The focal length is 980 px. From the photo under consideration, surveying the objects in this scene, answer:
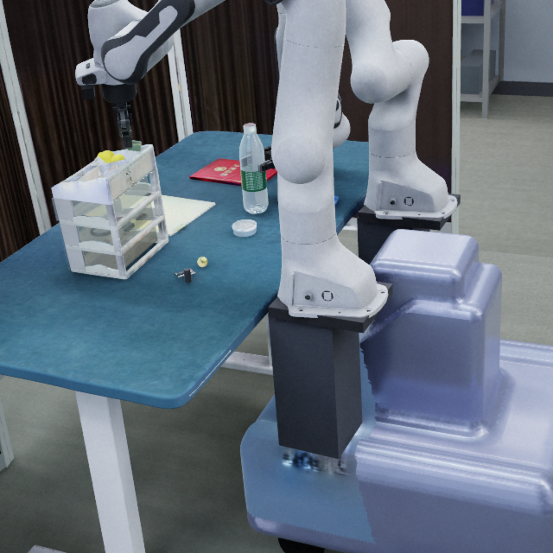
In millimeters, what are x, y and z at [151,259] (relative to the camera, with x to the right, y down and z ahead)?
(-288, -39, 2251)

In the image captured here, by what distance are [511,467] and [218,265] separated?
2.494ft

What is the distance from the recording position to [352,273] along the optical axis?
191.3cm

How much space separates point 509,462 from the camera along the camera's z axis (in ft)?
6.763

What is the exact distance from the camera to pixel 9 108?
9.308 feet

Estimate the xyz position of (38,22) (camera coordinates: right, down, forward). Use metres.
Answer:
(-0.686, -0.731, 2.799)

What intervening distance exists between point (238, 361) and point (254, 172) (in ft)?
3.097

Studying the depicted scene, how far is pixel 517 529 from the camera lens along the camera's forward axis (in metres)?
2.002

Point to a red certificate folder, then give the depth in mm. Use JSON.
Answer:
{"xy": [231, 174], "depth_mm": 2688}

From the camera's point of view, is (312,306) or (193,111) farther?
(193,111)

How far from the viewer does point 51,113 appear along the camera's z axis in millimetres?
2907

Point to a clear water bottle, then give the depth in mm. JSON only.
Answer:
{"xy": [254, 179], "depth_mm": 2392}

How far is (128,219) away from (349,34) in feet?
2.139

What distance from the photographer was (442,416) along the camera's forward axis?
2168mm

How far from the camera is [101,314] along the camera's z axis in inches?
79.81

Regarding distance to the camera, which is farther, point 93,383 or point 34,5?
point 34,5

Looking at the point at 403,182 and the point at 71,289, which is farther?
the point at 403,182

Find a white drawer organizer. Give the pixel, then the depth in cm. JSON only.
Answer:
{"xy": [85, 232], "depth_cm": 216.4}

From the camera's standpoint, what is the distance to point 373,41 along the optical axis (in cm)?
217.5

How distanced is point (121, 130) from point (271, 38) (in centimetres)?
120.2
